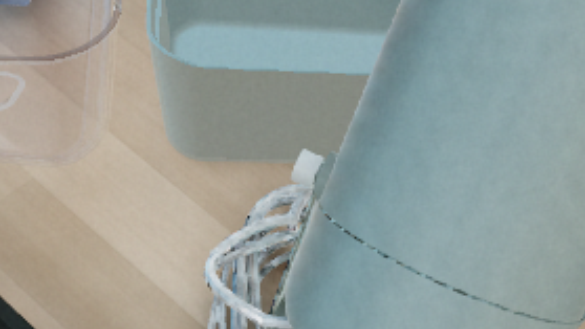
dist the surface at 575,317 to the surface at 143,63, in millimeters? about 299 millimeters
How much distance lies between the surface at 107,269 and the surface at 237,323, point to point, in millimeters? about 92 millimeters
Now find how far the surface at 544,122 is from the surface at 61,275. Give it in millimeters. about 245 millimeters
For this image, determine the depth of the surface at 107,269. Give it in millimeters. about 350 millimeters
By how much does the camera's distance to the surface at 143,63 exceed its distance to the surface at 544,122, in millimeters? about 233 millimeters
checking depth order, the surface at 61,275 or the surface at 237,323 nearer the camera? the surface at 237,323
